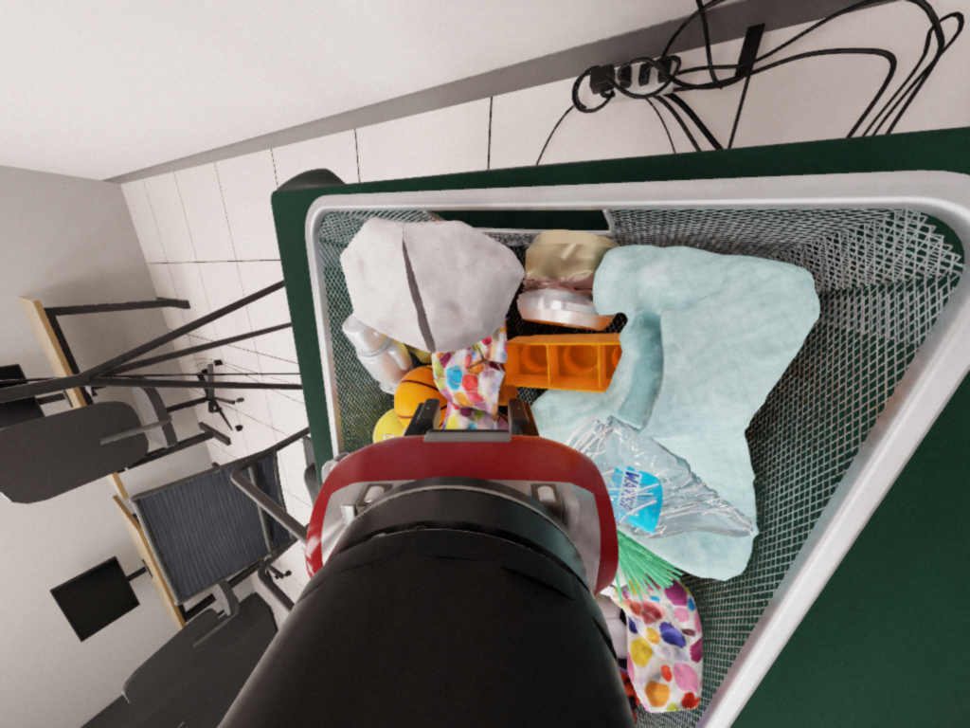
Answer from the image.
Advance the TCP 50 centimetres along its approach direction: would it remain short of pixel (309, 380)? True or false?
False
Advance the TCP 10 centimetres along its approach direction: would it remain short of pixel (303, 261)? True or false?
True
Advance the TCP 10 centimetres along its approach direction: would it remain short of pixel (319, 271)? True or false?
False
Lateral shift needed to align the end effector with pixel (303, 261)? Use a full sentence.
The left/right gap between the gripper fingers and pixel (303, 261) measures 21.1 centimetres to the left.
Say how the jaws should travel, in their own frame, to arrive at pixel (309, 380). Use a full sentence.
In the end effector's own frame, reaching pixel (309, 380) takes a move of 24.4 centimetres to the left, 6.0 centimetres down and 21.2 centimetres forward.
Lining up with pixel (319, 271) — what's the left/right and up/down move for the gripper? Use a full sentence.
Before approaching pixel (319, 271), the arm must first move 12.1 centimetres to the left and 9.1 centimetres up.
